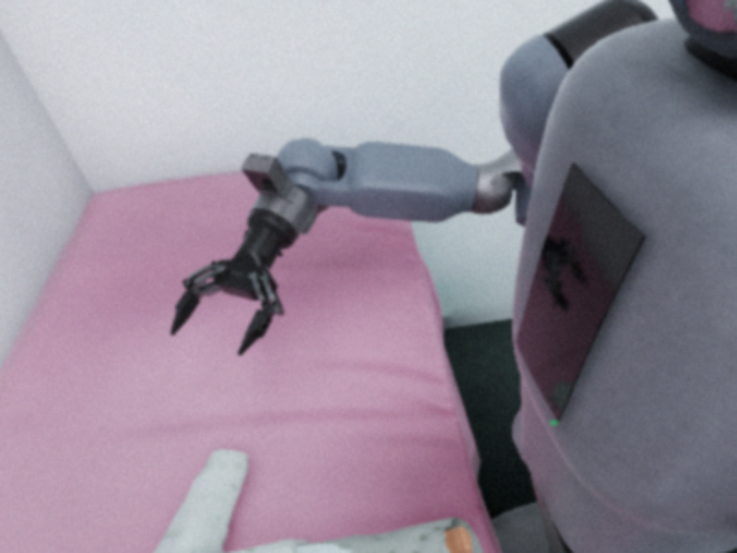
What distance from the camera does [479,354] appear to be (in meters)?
1.784

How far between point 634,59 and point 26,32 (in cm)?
131.2

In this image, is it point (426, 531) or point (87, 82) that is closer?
point (426, 531)

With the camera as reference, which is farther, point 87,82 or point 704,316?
point 87,82

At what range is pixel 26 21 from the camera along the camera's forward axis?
3.802 feet

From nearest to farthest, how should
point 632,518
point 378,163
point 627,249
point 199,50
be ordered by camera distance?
point 627,249, point 632,518, point 378,163, point 199,50

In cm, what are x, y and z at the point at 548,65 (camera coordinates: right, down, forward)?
(13.8, -16.0, 40.5)

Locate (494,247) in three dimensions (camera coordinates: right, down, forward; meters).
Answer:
(0.404, -0.089, 1.665)

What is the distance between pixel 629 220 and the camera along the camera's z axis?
24.4 centimetres

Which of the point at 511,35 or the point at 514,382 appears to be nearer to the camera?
the point at 511,35

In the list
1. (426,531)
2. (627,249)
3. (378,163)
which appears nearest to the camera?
(627,249)

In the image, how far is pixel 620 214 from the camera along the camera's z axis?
248mm

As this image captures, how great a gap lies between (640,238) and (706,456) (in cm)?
10.7

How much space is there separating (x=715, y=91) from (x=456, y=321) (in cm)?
166.9

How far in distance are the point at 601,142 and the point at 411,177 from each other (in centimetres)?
47.9

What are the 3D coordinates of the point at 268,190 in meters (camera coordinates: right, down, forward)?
(-0.133, -0.113, 0.711)

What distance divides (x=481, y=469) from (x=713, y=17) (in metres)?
1.447

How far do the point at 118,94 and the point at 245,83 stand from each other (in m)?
0.295

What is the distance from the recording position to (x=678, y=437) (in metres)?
0.243

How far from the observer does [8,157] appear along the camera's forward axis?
43.72 inches

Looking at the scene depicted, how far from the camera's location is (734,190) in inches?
7.84

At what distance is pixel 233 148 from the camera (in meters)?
1.378

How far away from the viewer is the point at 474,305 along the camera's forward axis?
1.826 m
